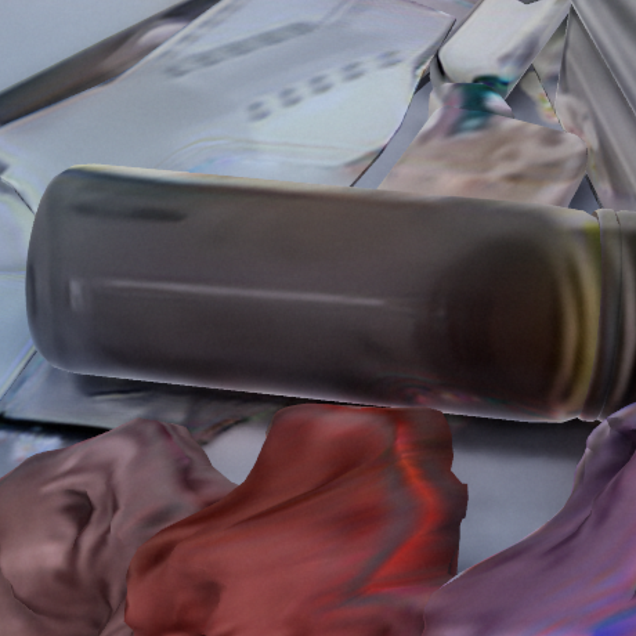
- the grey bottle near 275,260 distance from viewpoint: 0.376 metres.
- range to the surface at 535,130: 0.506 metres.
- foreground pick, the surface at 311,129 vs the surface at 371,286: The surface at 371,286.
